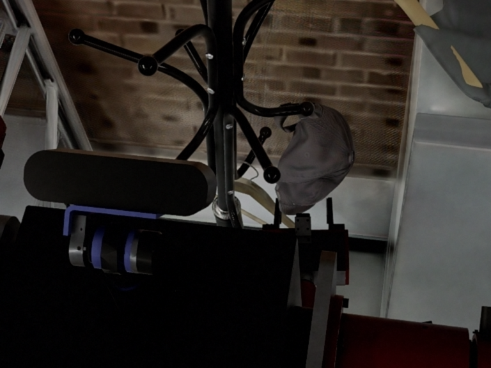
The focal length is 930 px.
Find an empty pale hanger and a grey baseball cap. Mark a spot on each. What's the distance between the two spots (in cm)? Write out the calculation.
Empty pale hanger: pixel (242, 184), depth ~ 178.8 cm
Grey baseball cap: pixel (311, 180), depth ~ 142.4 cm
Difference in the image plane ~ 10.6 cm
Depth difference = 178.8 - 142.4 = 36.4 cm
Total distance = sqrt(difference in the image plane**2 + depth difference**2) = sqrt(10.6**2 + 36.4**2) = 37.9 cm
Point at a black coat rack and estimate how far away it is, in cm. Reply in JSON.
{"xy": [227, 209], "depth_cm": 172.7}
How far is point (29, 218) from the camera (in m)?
0.949
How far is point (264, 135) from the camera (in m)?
1.719
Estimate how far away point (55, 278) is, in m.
0.914
